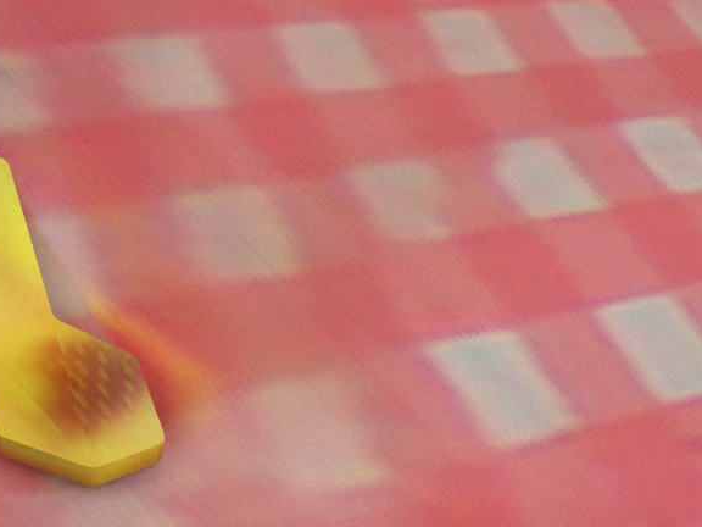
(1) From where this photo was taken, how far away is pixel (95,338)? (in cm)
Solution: 30.0 centimeters
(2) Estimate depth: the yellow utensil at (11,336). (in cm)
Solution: 29.5 centimeters
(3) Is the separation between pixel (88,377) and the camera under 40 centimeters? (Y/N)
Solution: Y
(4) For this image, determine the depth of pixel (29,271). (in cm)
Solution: 31.0 centimeters
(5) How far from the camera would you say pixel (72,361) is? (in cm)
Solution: 29.3 centimeters
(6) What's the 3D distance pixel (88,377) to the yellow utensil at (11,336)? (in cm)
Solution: 2.3 centimeters
